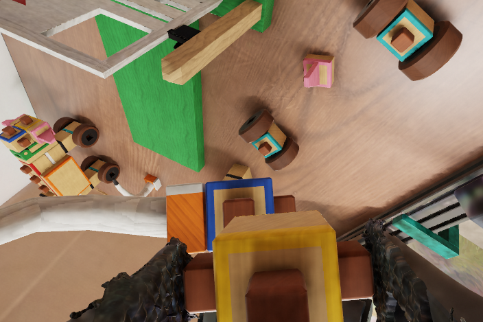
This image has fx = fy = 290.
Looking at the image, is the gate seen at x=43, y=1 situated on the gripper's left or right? left
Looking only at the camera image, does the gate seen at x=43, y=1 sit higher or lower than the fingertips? higher
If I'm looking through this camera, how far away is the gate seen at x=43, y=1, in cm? 23.4 cm
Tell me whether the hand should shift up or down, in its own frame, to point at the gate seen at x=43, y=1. up
